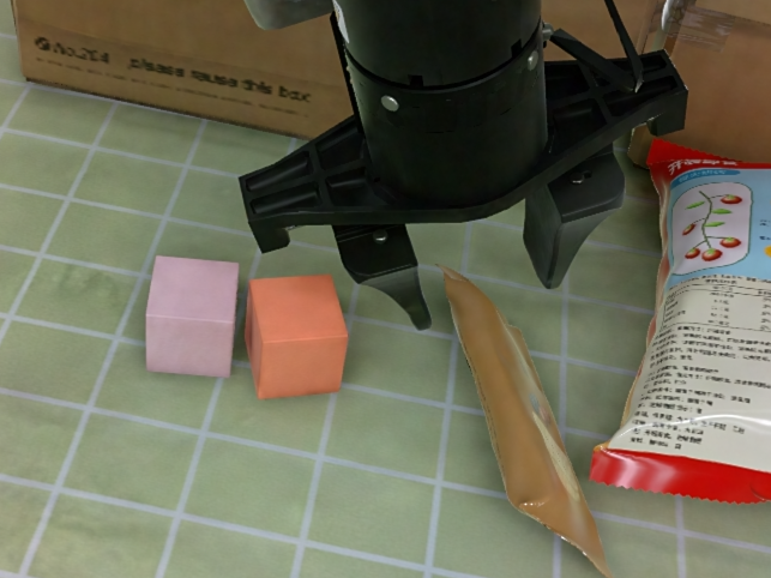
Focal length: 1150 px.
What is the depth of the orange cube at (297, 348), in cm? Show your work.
Physical span ≈ 4.9 cm
Endpoints: (292, 277), (301, 395)
Apparent span = √((301 - 292)² + (395 - 277)²) = 118 px
Distance from the camera = focal length × physical span / apparent span = 1150 × 4.9 / 118 = 47.8 cm
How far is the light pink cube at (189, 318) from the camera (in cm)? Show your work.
Physical span ≈ 4.8 cm
Endpoints: (185, 373), (195, 259)
Apparent span = √((195 - 185)² + (373 - 259)²) = 114 px
Distance from the camera = focal length × physical span / apparent span = 1150 × 4.8 / 114 = 48.4 cm
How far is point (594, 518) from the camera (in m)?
0.449
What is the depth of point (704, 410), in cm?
43.5
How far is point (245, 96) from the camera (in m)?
0.579
